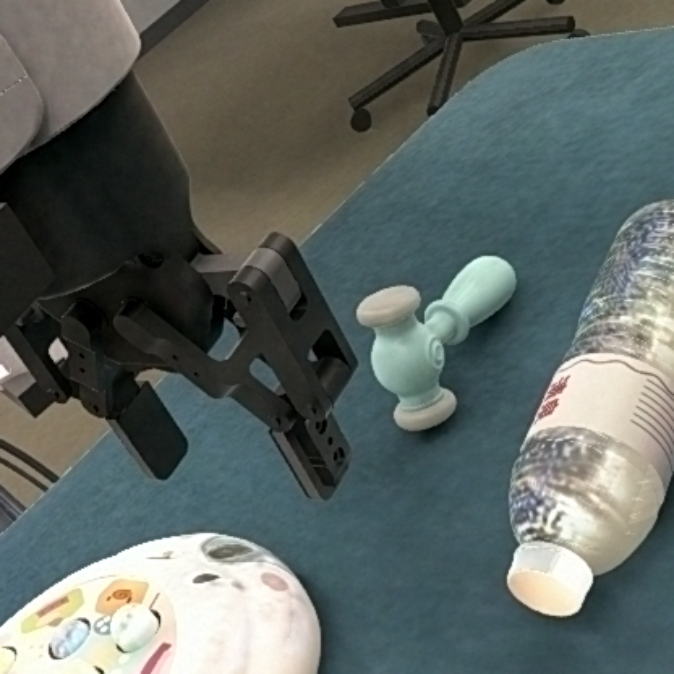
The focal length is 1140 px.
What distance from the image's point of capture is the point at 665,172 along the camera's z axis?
0.701 meters

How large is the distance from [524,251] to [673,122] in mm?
133

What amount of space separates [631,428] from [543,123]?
16.16 inches

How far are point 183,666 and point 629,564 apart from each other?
0.193m

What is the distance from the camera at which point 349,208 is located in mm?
885

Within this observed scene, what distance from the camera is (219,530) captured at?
64.1 cm

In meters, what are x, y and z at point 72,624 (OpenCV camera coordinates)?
(-0.128, 0.139, 0.540)

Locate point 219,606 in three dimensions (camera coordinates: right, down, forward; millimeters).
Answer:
(-54, 123, 515)

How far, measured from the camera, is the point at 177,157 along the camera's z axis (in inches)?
14.31

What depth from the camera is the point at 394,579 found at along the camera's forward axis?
542 millimetres

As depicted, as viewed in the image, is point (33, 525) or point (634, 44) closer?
point (33, 525)

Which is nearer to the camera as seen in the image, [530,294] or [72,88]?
[72,88]

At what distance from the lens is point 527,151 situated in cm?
81.1

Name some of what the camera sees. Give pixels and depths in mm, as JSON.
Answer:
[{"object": "green hammer", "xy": [473, 294], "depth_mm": 642}]

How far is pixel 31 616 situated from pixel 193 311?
281 mm

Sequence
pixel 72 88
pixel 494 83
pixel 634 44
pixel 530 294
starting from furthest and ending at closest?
pixel 494 83 > pixel 634 44 > pixel 530 294 > pixel 72 88

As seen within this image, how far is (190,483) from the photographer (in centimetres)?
69.4

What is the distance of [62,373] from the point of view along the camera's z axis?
1.453ft
